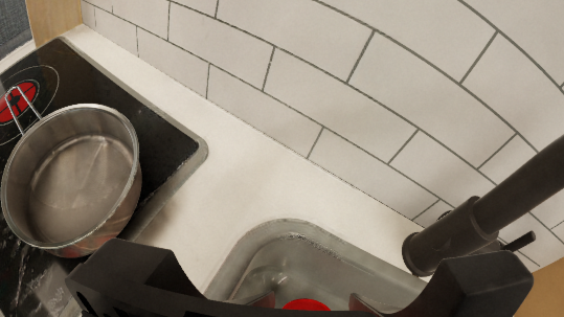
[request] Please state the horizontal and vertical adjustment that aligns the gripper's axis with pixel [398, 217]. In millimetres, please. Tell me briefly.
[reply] Translate 66 mm right and 16 mm up.
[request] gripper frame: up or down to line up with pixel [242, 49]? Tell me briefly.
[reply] Move up.
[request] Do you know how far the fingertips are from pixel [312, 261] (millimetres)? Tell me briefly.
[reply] 33 mm, roughly.
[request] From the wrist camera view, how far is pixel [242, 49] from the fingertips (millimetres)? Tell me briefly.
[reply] The fingertips are 164 mm from pixel [242, 49].
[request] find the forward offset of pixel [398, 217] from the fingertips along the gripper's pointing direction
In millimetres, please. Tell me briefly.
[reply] I'd say 66 mm.
